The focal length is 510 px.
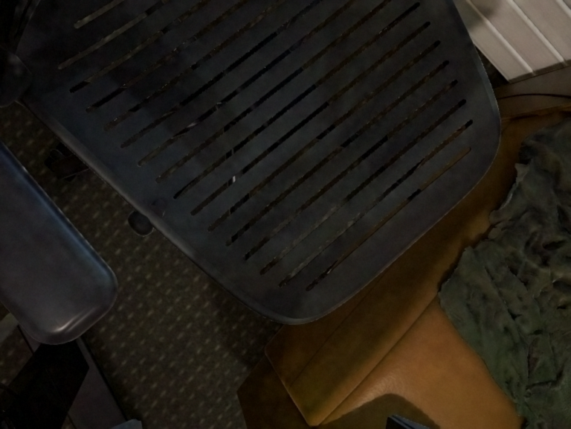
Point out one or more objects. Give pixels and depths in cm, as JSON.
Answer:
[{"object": "black office armchair", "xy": [250, 74], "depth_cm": 60.2}]

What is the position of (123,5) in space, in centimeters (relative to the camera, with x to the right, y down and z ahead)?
(-17.6, -22.6, 55.3)

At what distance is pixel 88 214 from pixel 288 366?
47.9 centimetres

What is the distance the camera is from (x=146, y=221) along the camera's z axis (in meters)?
0.54

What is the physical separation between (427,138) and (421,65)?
0.09 m

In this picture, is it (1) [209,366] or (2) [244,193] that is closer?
(2) [244,193]

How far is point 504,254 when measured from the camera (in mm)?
648

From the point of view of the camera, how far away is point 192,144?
1.885ft

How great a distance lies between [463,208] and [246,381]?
1.647 ft

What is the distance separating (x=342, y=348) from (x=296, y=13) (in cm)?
45.0

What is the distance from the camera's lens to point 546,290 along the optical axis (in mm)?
636

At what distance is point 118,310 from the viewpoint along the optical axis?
1.00 m

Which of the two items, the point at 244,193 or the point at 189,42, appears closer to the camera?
the point at 244,193

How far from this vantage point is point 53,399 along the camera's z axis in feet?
2.29

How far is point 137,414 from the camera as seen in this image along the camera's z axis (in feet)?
3.34

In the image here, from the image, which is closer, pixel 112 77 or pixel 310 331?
pixel 112 77

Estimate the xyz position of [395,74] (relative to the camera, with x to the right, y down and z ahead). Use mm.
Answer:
(239, -302, 1106)

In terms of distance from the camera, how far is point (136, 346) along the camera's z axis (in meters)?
1.01
